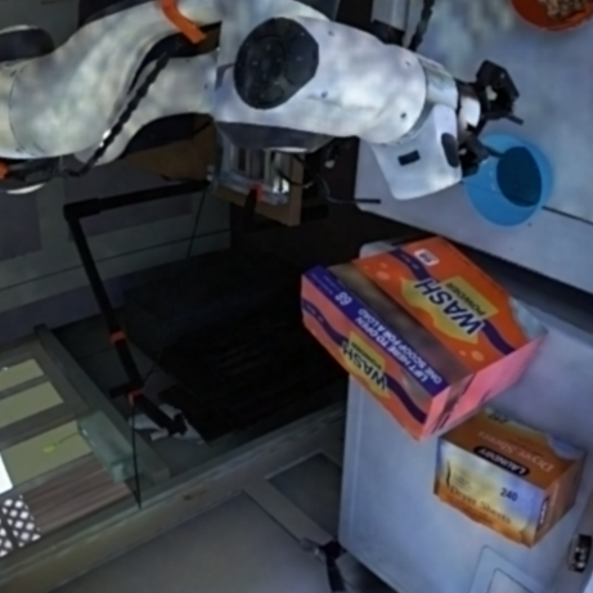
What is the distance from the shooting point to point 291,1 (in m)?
0.45

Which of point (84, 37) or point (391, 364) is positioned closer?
point (84, 37)

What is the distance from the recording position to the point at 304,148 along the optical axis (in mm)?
485

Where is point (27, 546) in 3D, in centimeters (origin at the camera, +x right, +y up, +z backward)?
(-78.7, -65.1, -144.4)

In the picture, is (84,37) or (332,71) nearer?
(332,71)

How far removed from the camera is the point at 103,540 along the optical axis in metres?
1.49

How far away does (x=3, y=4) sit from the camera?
1.72m

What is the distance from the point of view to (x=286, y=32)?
1.254ft

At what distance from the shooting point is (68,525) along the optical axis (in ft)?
5.01

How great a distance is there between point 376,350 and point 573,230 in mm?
295

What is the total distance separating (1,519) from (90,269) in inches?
34.46

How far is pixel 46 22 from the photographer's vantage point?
1843 millimetres

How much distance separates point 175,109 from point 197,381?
103.3 centimetres

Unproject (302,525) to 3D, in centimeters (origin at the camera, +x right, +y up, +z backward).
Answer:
(0.7, -63.6, -155.8)

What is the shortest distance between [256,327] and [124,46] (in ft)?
5.43

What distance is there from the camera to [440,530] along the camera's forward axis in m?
0.99
